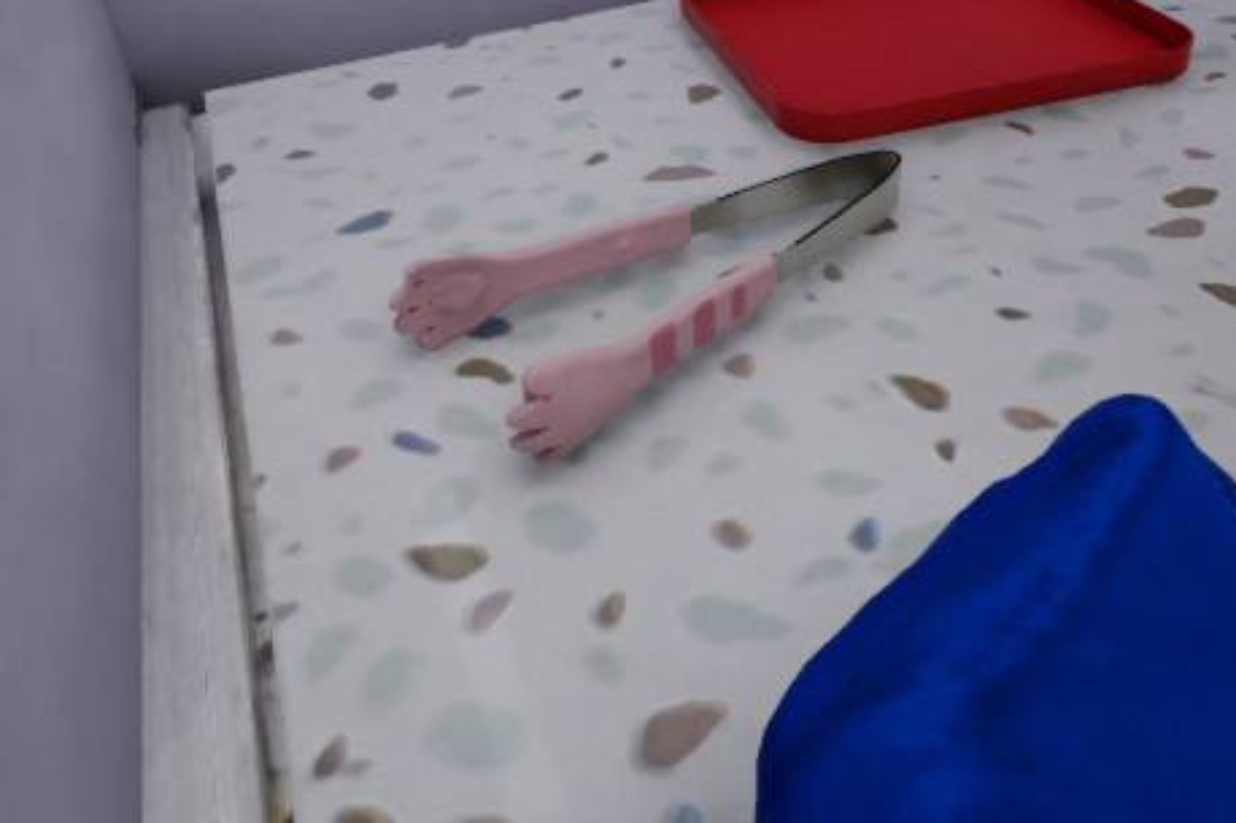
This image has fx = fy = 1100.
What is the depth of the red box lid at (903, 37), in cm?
51.6
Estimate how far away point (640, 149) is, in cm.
43.7
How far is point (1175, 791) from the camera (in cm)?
10.0
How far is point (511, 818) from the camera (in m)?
0.209
